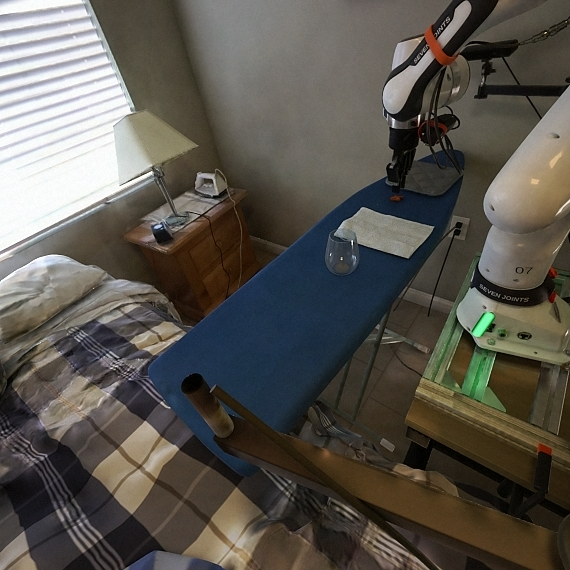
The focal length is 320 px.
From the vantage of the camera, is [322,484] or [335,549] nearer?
[322,484]

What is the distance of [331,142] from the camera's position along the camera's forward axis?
5.206 ft

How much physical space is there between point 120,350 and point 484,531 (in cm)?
105.7

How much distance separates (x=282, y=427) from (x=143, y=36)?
1.973 metres

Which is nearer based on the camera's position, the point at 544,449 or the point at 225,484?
the point at 544,449

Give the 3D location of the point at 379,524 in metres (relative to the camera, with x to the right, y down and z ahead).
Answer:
(0.051, 0.130, 0.171)

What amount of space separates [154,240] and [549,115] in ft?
5.200

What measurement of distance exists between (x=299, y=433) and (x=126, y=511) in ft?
1.331

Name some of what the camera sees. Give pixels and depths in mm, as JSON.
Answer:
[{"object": "glass cup", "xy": [339, 251], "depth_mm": 784}, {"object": "white pillow", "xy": [34, 285], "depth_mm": 1171}, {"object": "brown wooden furniture", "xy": [214, 282], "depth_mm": 1926}, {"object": "cloth", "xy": [401, 242], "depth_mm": 899}, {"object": "table lamp", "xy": [154, 146], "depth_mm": 1358}, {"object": "black alarm clock", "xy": [164, 235], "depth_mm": 1558}]

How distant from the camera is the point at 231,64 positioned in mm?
1667

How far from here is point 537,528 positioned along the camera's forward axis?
14.5 cm

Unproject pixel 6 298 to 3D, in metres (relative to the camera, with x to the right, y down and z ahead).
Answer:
(-0.993, 0.047, 1.121)

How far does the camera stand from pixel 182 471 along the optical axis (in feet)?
2.250

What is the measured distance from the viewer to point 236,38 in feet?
5.103

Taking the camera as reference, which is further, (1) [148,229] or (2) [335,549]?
(1) [148,229]

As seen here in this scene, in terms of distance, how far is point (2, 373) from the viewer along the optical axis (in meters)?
0.983

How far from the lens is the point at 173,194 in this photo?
2016 millimetres

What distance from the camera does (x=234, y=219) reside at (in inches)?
75.64
